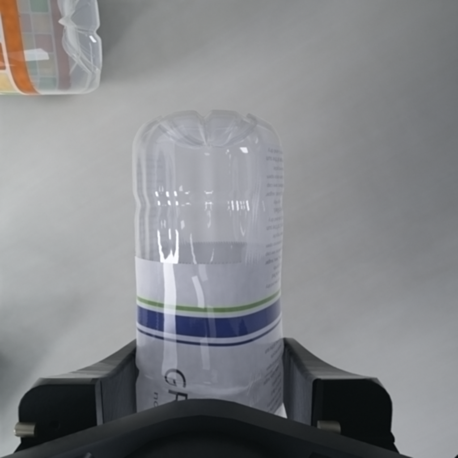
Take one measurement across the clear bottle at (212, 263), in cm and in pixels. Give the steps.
Physical size ≈ 5.7 cm
Edges: (135, 263), (281, 263)
Size in pixels = 281 - 135 = 146 px
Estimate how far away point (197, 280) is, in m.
0.144
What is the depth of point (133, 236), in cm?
25.8
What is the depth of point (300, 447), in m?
0.099
